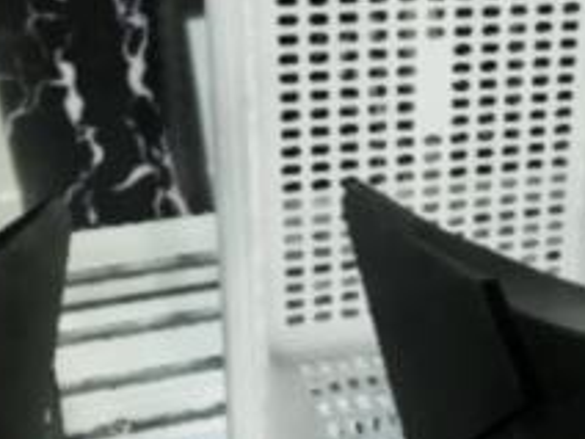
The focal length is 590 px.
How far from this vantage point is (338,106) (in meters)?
0.307

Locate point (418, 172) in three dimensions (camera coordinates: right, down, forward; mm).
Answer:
(67, -27, 332)

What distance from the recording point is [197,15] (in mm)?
280

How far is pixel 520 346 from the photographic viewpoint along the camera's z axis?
0.076 meters

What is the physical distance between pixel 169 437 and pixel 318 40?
236mm

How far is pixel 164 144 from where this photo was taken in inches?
11.56

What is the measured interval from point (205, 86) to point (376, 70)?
9.2 centimetres

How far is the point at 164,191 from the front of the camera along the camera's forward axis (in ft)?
0.987

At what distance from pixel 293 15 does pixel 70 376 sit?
22.4 cm

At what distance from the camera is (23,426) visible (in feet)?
0.354

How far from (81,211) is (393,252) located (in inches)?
8.51

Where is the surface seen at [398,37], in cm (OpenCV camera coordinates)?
(5.5, -9.7, 31.4)

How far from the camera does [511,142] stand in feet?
1.128

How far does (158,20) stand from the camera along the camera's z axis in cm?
27.5

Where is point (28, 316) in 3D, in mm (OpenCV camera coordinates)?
(-51, 18, 111)

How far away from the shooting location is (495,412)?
0.268ft
